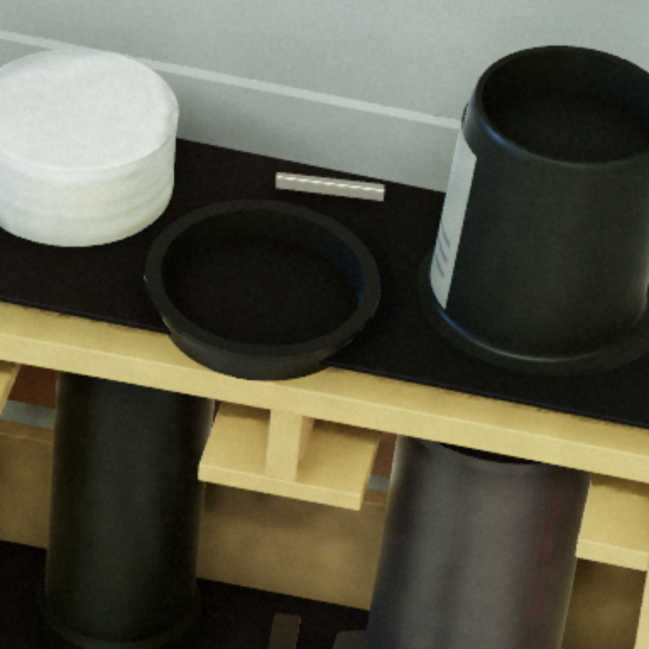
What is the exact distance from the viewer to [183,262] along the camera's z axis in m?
1.24

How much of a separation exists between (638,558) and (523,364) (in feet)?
0.24

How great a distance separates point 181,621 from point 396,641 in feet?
0.29

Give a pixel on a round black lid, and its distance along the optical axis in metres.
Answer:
(215, 354), 1.200 metres

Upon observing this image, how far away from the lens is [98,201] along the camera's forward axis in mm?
1232

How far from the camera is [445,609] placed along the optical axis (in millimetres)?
1281

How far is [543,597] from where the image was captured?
4.216ft

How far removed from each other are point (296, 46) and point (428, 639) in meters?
0.20

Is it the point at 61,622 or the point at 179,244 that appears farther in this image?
the point at 61,622

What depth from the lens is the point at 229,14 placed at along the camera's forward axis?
1299mm

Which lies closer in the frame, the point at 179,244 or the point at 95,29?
the point at 179,244

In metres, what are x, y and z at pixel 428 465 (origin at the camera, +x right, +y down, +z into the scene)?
(0.034, 0.046, 1.254)

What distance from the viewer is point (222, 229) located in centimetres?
124.6

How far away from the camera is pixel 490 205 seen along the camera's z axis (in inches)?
46.86

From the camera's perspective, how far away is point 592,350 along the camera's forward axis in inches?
47.78

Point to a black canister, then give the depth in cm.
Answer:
[531, 293], 119.8 cm

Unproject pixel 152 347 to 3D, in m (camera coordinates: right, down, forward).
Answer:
(-0.054, 0.007, 1.215)

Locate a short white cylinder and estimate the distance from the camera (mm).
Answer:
(46, 163), 1223 mm

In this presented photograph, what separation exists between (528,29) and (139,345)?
6.85 inches
